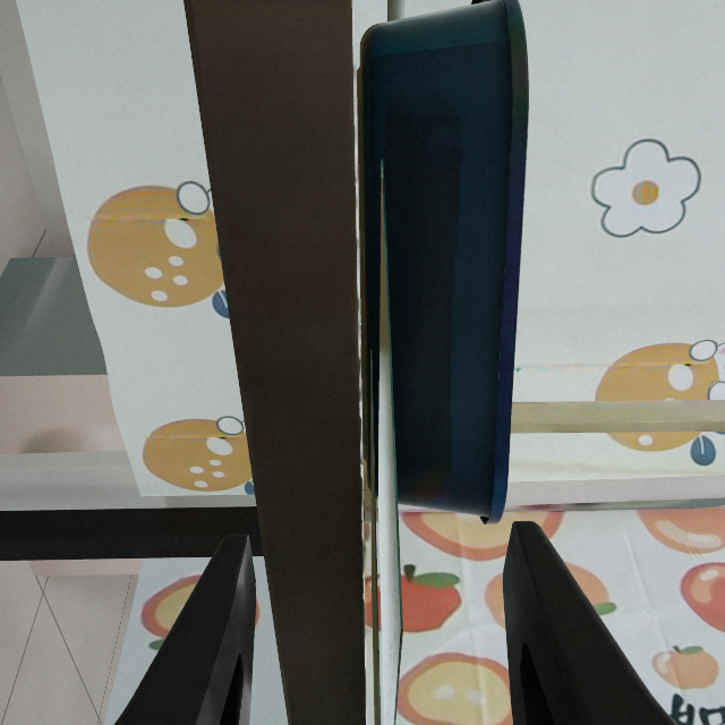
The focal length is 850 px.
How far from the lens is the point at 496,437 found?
0.364 m

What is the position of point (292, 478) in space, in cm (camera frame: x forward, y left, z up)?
(14.0, 1.1, -1.9)

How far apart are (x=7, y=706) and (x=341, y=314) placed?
76.01 inches

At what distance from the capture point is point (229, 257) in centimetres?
11.2

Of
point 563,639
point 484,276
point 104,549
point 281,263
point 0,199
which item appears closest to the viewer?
point 563,639

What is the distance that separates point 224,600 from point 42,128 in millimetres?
1956

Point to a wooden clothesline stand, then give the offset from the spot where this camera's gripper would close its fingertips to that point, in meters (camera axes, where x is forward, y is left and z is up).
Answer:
(535, 414), offset (0.591, -0.142, -0.017)

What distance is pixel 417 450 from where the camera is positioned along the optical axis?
1.241ft

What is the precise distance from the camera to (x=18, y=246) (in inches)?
73.08

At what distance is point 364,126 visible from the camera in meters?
0.335

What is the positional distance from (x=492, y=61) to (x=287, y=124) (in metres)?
0.244

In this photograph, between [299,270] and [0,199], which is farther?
[0,199]

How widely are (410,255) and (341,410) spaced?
22.2 centimetres

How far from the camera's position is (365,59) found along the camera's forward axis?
1.097 feet

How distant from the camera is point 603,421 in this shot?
0.701m

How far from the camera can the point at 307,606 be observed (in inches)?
6.48

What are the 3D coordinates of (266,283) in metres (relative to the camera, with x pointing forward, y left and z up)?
(0.115, 0.013, 0.011)

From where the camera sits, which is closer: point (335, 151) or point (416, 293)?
point (335, 151)
